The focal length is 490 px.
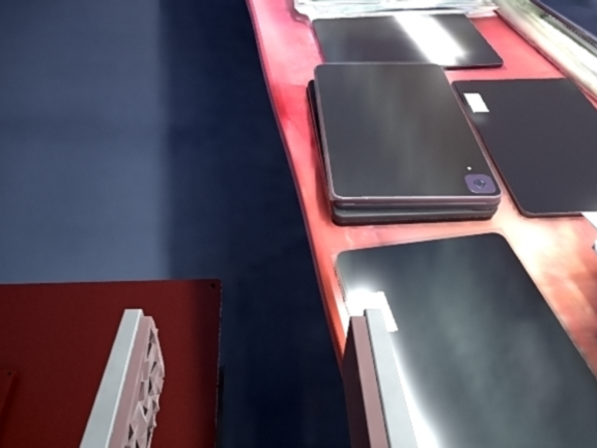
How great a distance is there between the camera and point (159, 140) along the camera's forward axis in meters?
1.767

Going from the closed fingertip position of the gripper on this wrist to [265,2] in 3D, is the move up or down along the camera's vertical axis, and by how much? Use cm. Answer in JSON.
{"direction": "up", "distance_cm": 40.0}

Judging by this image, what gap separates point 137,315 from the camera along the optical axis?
0.322 feet

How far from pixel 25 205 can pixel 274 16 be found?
1.128 meters

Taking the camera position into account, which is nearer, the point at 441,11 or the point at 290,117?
the point at 290,117

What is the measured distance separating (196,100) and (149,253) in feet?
2.621

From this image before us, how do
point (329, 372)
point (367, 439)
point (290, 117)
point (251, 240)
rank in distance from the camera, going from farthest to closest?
point (251, 240), point (329, 372), point (290, 117), point (367, 439)

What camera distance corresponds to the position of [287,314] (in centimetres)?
128.9

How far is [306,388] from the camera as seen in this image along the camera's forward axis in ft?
3.788

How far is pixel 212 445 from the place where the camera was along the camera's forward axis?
79.4 centimetres

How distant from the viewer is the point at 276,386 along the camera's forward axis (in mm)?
1154

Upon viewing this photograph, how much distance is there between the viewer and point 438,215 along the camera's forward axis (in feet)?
1.575

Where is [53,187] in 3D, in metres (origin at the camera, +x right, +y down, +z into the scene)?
(-0.806, -0.121, 1.577)

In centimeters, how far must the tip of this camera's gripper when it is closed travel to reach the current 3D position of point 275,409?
108.5

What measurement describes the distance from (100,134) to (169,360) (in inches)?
46.08

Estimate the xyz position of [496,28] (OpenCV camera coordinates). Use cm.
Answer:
(30.9, -30.5, 79.0)

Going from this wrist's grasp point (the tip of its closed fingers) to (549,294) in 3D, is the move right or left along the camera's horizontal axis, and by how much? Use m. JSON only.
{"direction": "right", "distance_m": 0.227}

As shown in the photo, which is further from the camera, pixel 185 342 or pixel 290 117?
pixel 185 342

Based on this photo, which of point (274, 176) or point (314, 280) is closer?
point (314, 280)

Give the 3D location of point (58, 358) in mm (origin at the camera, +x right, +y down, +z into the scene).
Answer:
(-441, 246, 881)

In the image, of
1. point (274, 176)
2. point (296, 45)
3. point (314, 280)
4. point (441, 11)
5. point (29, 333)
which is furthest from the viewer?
point (274, 176)

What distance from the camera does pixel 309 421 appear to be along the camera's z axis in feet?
3.616

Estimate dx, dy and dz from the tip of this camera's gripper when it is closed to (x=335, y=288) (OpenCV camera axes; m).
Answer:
(0.041, 0.031, 0.326)

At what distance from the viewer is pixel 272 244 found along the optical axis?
145.3 centimetres

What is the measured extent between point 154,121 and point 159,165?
0.855 ft

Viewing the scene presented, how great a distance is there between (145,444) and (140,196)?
1.553m

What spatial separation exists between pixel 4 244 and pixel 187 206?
54.2cm
